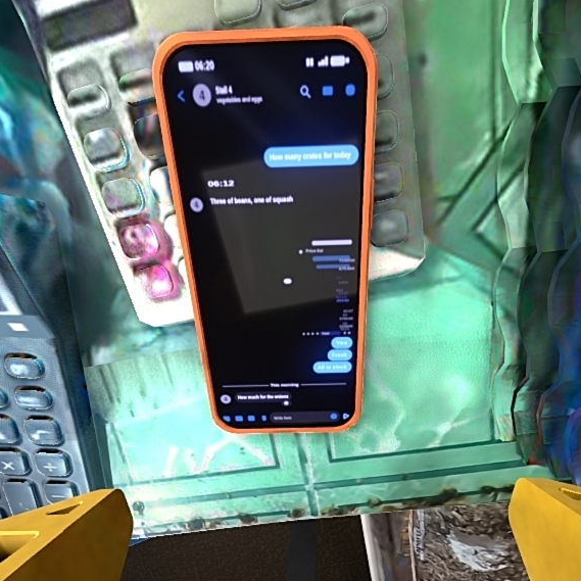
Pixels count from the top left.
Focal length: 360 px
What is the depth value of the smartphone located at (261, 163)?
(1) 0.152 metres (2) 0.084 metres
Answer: (1)
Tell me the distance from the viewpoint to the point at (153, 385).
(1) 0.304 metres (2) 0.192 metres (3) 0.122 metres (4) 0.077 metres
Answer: (2)
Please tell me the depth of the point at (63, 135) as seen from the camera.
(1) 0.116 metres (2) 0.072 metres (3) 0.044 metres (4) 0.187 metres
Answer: (4)
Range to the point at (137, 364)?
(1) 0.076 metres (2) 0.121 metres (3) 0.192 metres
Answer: (3)
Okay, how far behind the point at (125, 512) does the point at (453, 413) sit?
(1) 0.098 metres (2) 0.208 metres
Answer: (1)
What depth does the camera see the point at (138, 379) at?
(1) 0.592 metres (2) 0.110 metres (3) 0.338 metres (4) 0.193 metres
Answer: (4)
